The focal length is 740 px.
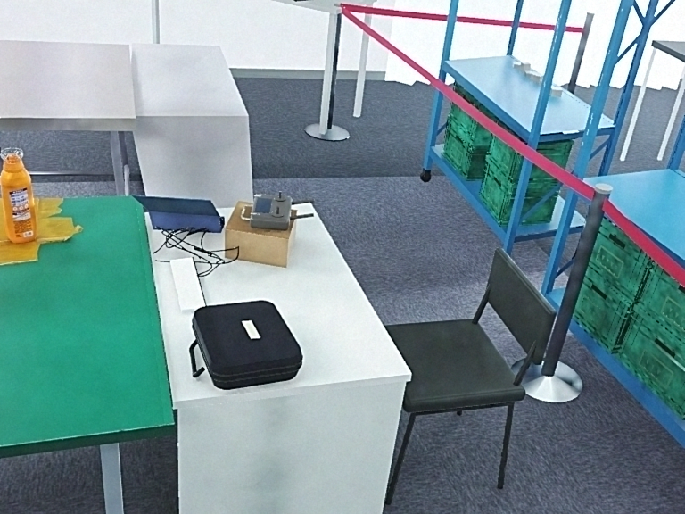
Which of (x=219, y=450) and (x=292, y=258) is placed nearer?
(x=219, y=450)

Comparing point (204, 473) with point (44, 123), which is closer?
point (204, 473)

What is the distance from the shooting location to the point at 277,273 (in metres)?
2.330

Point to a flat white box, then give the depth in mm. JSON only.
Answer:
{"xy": [184, 279], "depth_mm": 2224}

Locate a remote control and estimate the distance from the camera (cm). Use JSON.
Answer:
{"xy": [265, 208], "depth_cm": 237.4}

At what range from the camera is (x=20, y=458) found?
2.515m

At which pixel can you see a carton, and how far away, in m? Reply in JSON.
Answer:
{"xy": [271, 245], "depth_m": 2.329}

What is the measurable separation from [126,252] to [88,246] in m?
0.123

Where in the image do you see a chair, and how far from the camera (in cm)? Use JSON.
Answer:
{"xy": [435, 352], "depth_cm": 249.7}

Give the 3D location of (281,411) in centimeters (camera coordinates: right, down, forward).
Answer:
(-15.7, 39.9, 190.1)

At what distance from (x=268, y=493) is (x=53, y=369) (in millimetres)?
668

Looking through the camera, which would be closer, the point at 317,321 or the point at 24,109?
the point at 317,321

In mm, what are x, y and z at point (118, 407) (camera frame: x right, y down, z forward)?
(-525, 352, 1726)

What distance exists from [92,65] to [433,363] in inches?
97.18

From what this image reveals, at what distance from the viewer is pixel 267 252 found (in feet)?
7.691

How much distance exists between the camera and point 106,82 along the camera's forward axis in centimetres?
357.3

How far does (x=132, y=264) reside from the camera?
2265 millimetres

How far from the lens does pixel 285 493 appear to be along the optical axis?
206.3 cm

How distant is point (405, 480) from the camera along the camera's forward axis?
2.600 m

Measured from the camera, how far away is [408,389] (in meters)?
2.314

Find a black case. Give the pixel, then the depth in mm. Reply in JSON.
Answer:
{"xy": [230, 335], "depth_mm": 1875}

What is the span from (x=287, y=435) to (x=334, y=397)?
0.531 ft
